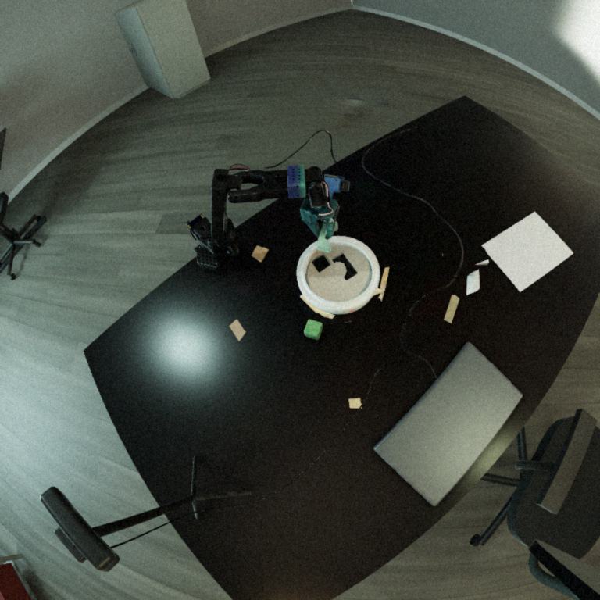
<question>Kindly provide the distance between the laptop at pixel (476, 398) and the point at (108, 369). Reply in plain English.</question>
<answer>It comes to 816 millimetres.</answer>
<question>What's the camera depth reading for the paper sheet at pixel (530, 237)? Reply in plain English.</question>
<answer>Around 664 millimetres.</answer>
<question>Which of the two, the white round container at pixel (335, 279) or the laptop at pixel (476, 398), is further from the camera? Reply in plain English.</question>
<answer>The white round container.</answer>
<question>Next, the distance between the paper sheet at pixel (530, 237) and the white round container at pixel (335, 279). Reply in plain English.</question>
<answer>557 millimetres</answer>
<question>From the camera's point of view, how much farther is the point at (124, 270) than the point at (212, 476)? Reply in plain English.</question>
<answer>About 1144 millimetres.</answer>
<question>In this picture, how far from the camera is the point at (274, 387)? Reply in plain English.</question>
<answer>It's 593 millimetres away.</answer>
<question>farther from camera: the point at (176, 490) or the point at (108, 369)? Reply in plain English.</question>
<answer>Farther: the point at (108, 369)</answer>
